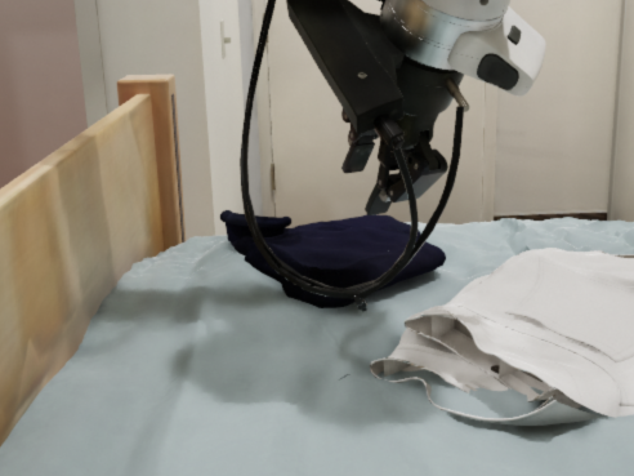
Q: What's the as-the-crow-flies distance from point (93, 417) to point (376, 391), in inches?
A: about 8.1 inches
Q: Please report the distance between the lens and point (125, 155). Use inches.
A: about 36.6 inches
Q: What's the distance from my viewpoint to point (93, 417), in inches?
A: about 23.0 inches
Q: From the camera's point of view, which is nearer: point (463, 382) or point (214, 83)?
A: point (463, 382)
Q: What is the depth value of point (335, 14), in inches?
A: about 25.1 inches
Q: At what distance from the camera does point (376, 391) appear, in inches?
A: about 25.4 inches
Q: Camera-to-point (391, 196) range, in inches?
A: about 28.6 inches
